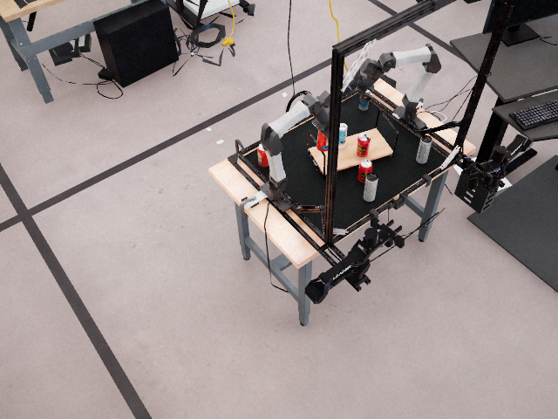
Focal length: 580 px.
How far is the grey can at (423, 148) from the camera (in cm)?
314.0
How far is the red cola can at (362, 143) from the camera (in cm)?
297.2
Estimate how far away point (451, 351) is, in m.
3.24
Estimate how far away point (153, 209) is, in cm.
393.7
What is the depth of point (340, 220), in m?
2.78
